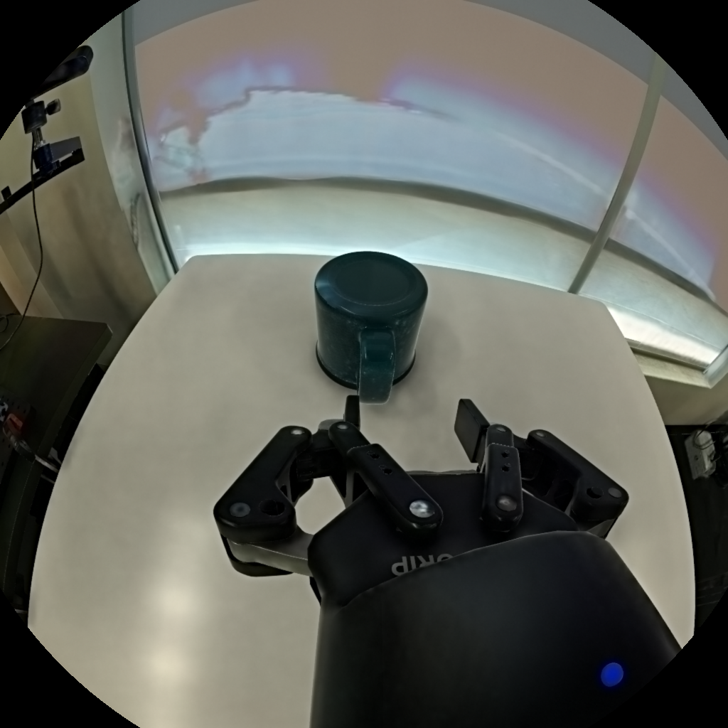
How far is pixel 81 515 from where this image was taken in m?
0.16

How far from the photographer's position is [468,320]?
1.144 feet

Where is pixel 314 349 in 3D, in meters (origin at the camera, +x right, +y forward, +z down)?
(-0.052, 0.306, -0.015)

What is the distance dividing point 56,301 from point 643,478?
1.86 meters

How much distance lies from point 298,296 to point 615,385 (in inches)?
17.47

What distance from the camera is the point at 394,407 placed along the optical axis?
268 millimetres

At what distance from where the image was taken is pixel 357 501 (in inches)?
3.29

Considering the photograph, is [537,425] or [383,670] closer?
[383,670]

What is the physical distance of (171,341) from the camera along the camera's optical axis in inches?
11.96

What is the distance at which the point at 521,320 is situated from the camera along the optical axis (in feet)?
1.17

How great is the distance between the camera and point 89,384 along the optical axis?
1170 millimetres

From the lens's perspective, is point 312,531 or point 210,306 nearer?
point 312,531

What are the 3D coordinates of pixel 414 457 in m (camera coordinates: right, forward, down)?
(0.043, 0.238, 0.079)

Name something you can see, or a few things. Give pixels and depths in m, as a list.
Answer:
- dark teal mug (384,308): 0.211 m

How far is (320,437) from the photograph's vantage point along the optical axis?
123 mm

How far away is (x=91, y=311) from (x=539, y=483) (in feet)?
4.65

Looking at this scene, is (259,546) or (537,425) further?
(537,425)

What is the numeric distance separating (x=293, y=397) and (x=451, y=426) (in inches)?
5.88
